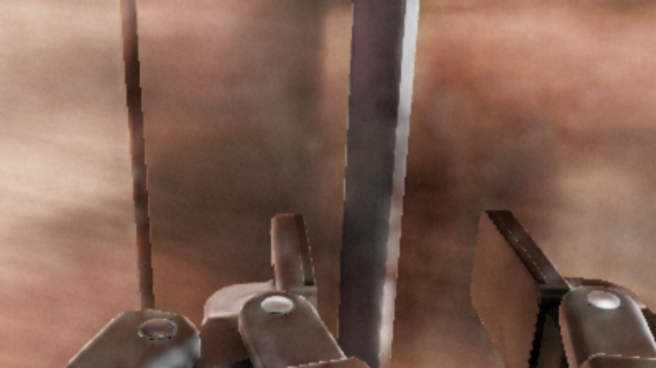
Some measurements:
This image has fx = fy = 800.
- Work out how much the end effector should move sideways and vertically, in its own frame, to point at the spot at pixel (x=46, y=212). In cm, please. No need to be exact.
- Left by 9cm and down by 2cm
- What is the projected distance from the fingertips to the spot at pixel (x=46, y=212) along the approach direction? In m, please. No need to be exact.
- 0.07m
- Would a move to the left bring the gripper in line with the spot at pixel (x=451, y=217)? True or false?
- False
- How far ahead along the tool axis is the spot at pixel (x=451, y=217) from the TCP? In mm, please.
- 15mm
